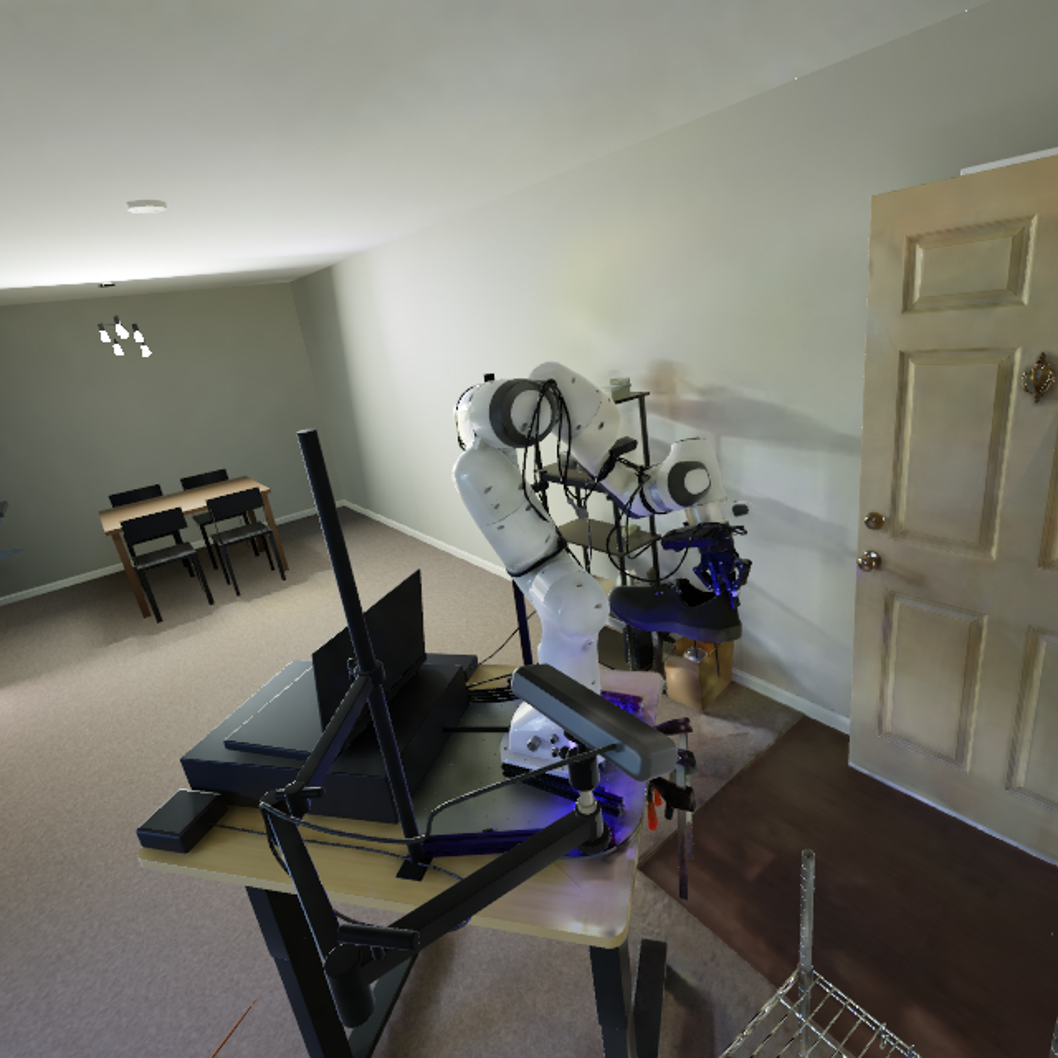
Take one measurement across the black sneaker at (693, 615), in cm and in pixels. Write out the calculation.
Physical size ≈ 24.2 cm
Edge pixels: (638, 585), (735, 639)
Size in the image = √((735 − 638)² + (639 − 585)²) = 111 px
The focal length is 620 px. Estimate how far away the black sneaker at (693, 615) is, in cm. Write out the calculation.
Depth = focal length × physical size / size in the image = 620 × 24.2 / 111 = 135.2 cm
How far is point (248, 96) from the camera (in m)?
1.59
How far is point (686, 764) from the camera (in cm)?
116.4
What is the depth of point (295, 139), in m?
1.97
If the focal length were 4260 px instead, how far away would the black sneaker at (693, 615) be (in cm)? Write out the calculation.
Depth = focal length × physical size / size in the image = 4260 × 24.2 / 111 = 928.8 cm
